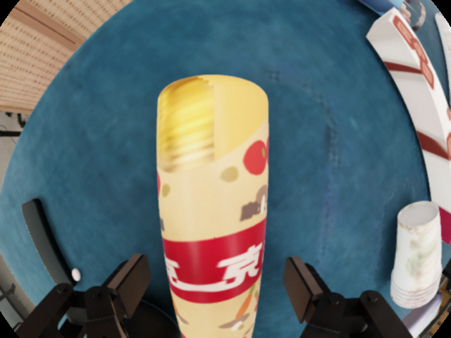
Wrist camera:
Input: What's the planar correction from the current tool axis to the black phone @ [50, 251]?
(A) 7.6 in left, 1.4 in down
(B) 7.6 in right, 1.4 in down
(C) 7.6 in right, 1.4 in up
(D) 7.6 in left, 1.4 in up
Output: (A)
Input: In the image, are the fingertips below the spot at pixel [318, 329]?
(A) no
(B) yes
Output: (A)
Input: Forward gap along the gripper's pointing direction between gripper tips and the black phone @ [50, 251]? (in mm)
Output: 18 mm
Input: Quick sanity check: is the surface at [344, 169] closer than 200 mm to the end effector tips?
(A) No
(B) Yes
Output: (B)
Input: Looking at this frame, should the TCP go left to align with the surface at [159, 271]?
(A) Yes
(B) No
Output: (A)
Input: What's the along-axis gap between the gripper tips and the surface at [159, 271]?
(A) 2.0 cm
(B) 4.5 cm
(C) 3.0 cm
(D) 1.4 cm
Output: (C)
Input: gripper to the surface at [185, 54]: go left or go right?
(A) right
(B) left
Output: (B)
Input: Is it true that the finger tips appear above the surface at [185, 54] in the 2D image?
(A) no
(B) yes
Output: (A)
